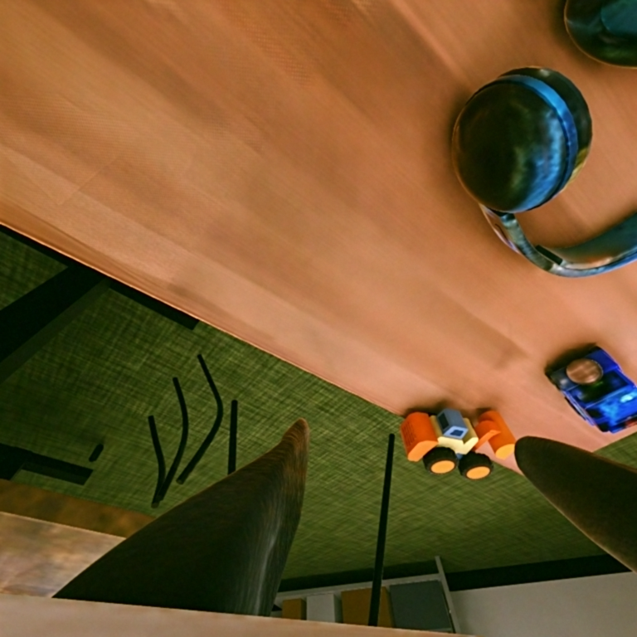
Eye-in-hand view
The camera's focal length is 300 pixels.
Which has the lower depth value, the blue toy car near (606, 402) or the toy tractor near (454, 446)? the blue toy car
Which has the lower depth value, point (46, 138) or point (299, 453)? point (299, 453)
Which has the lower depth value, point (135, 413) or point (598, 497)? point (598, 497)
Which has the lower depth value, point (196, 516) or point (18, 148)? point (196, 516)
